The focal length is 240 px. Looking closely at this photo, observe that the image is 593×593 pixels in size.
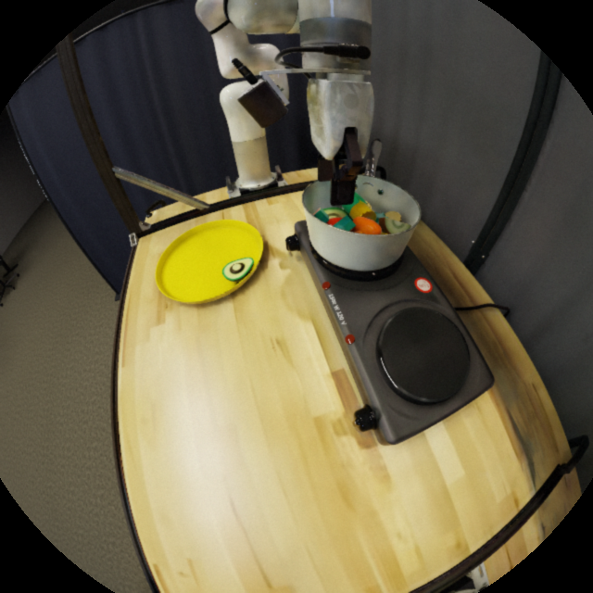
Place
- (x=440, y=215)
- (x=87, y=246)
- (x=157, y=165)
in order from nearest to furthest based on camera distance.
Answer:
(x=440, y=215), (x=157, y=165), (x=87, y=246)

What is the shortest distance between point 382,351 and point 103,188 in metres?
1.424

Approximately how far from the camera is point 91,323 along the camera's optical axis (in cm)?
133.6

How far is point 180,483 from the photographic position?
9.51 inches

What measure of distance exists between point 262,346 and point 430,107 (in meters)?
0.699

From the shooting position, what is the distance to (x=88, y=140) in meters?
0.323

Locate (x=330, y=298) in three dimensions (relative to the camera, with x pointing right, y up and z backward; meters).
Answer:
(0.049, -0.003, -0.348)

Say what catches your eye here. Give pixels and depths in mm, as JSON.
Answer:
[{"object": "electric stove", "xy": [387, 336], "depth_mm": 288}, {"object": "yellow round plate", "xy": [207, 257], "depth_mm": 504}, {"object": "green avocado", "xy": [240, 271], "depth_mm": 433}]

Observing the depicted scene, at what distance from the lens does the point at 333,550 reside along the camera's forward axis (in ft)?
0.593

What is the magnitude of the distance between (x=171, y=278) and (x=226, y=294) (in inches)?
6.06

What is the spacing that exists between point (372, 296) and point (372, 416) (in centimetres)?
17.3

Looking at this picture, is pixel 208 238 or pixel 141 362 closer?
pixel 141 362

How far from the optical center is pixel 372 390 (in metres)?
0.262

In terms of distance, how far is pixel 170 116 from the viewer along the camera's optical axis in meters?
0.740

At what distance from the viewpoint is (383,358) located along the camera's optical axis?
272 millimetres

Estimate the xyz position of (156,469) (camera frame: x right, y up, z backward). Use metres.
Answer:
(-0.211, -0.260, -0.251)

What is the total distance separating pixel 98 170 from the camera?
0.390 m

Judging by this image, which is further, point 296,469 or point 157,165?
point 157,165
